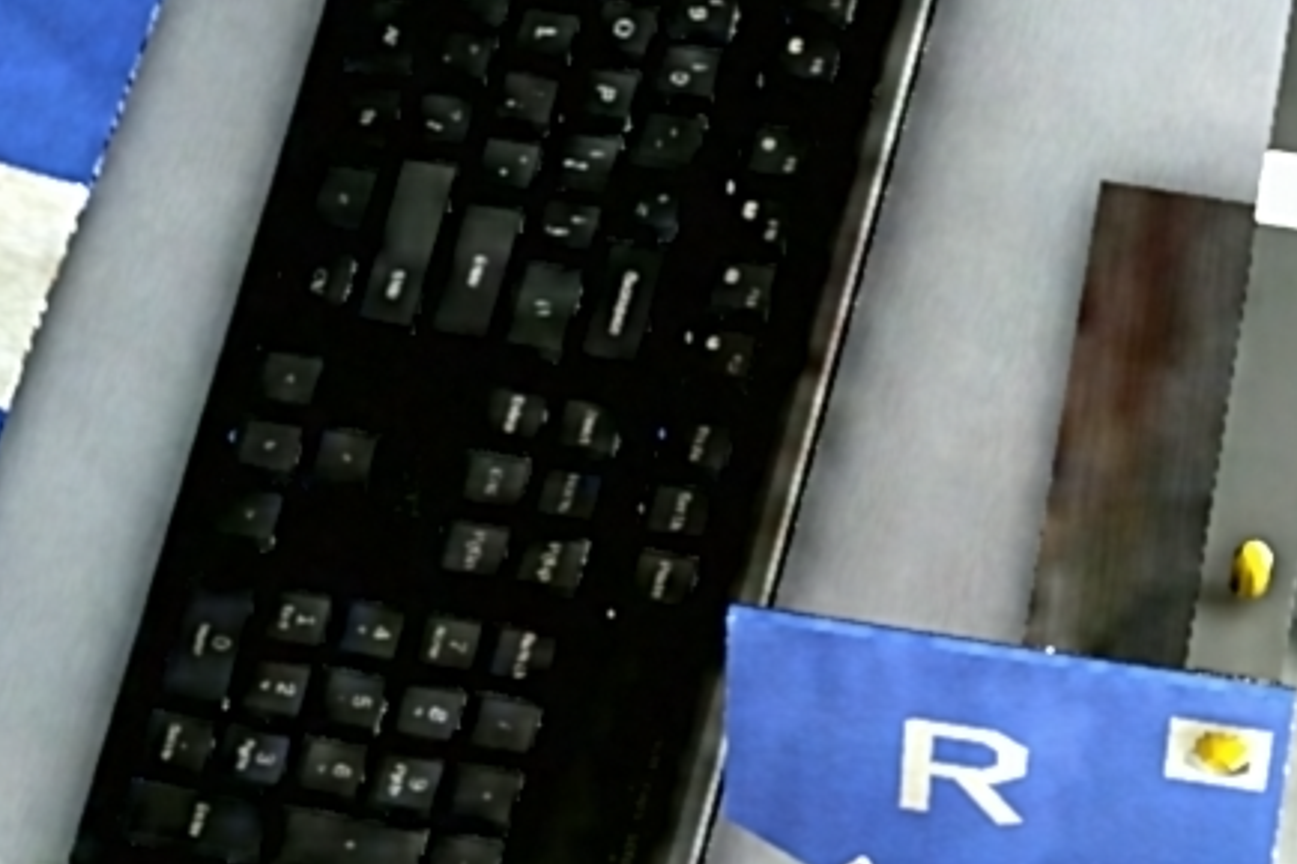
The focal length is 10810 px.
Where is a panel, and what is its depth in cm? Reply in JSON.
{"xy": [904, 754], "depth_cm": 250.1}
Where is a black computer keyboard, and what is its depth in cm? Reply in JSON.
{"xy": [479, 171], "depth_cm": 268.1}
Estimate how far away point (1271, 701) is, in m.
2.44
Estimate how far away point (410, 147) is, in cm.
268.8
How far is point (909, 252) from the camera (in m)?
2.71
